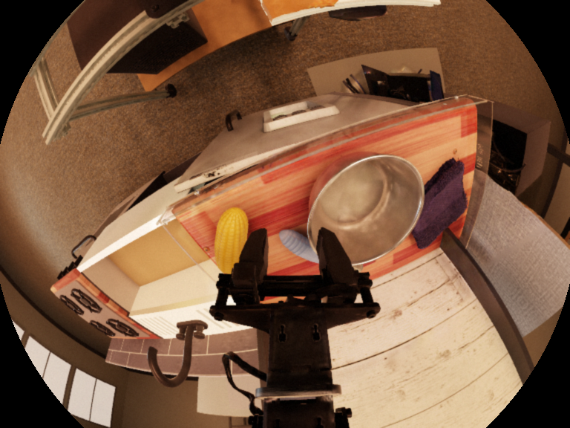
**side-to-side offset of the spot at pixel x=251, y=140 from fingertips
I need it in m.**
0.048 meters to the left.

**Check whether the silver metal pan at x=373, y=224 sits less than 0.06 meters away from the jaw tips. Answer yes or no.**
no

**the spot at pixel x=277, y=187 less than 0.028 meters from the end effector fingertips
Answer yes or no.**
no

